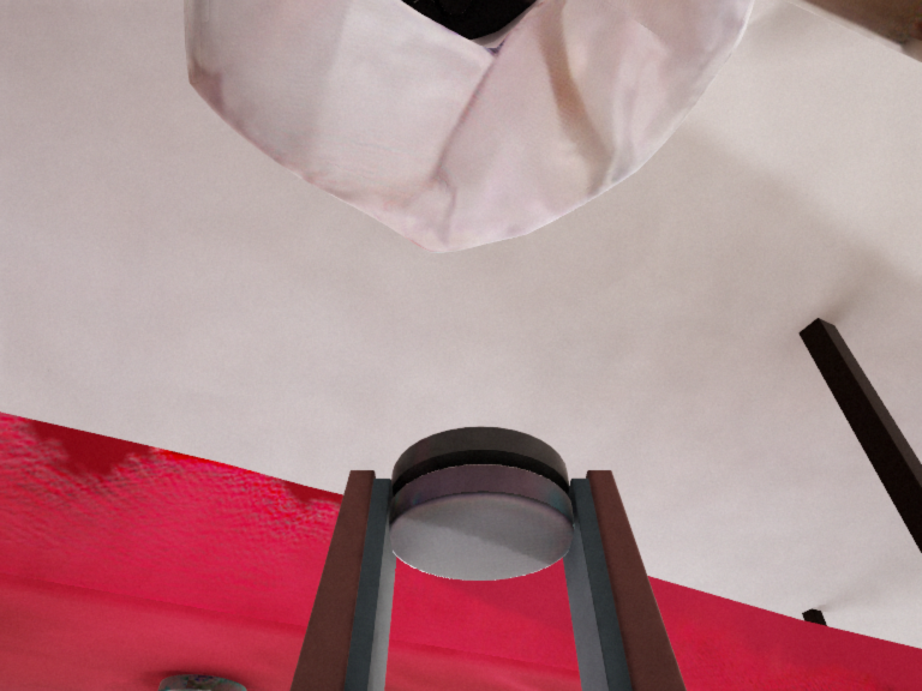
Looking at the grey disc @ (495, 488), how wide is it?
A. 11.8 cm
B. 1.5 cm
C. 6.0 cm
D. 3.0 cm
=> D.
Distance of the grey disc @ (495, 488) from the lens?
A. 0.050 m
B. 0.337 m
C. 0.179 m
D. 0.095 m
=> D.
